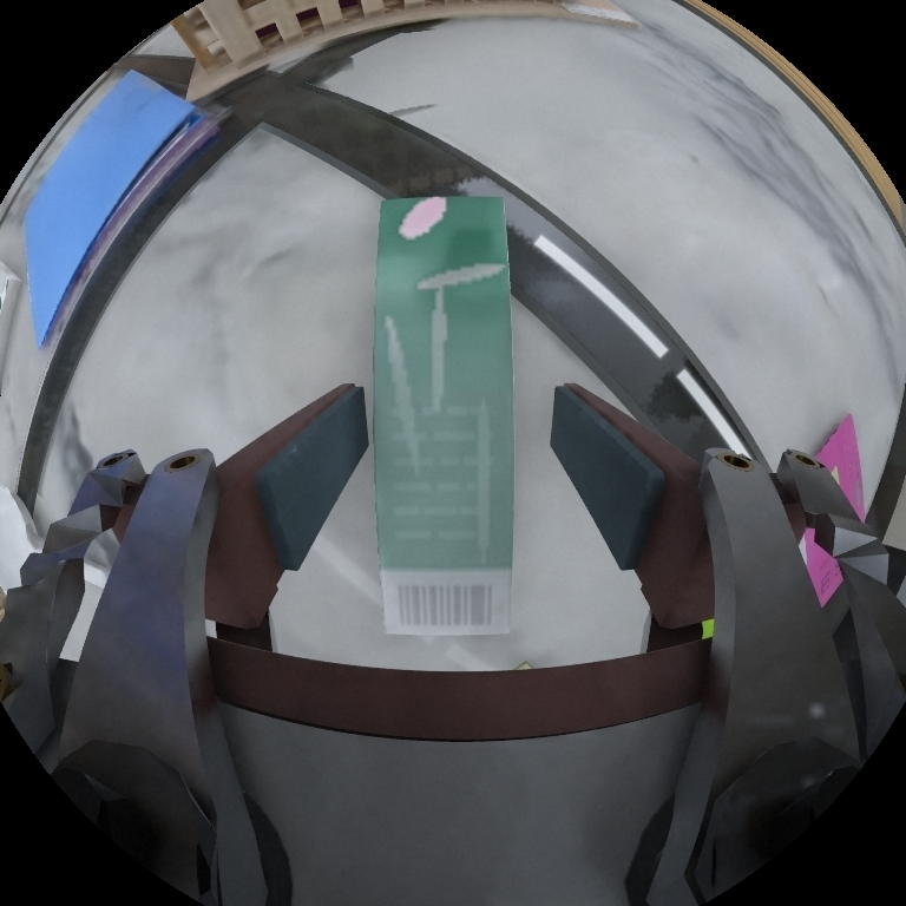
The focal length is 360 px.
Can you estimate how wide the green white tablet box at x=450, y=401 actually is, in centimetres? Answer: About 3.7 centimetres.
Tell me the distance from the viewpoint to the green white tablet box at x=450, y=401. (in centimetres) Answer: About 9.1 centimetres.
